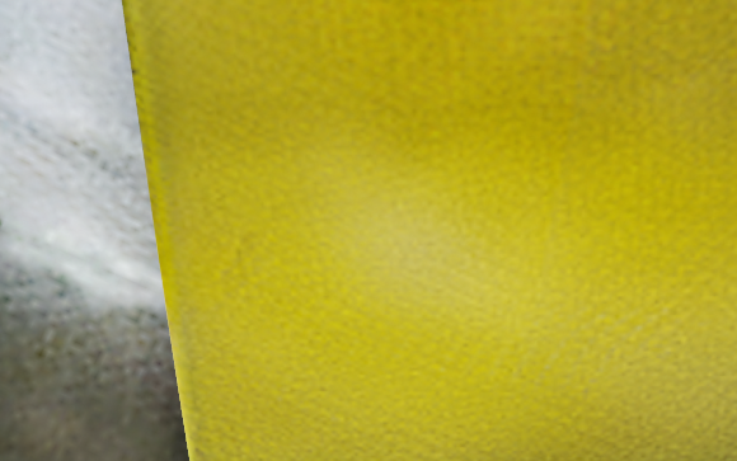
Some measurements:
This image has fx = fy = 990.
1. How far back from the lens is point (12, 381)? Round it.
That's 15cm.
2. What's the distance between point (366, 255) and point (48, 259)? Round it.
Roughly 6cm.
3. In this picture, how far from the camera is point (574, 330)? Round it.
Its depth is about 11cm.
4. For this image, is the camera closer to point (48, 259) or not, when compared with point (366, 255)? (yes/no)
No
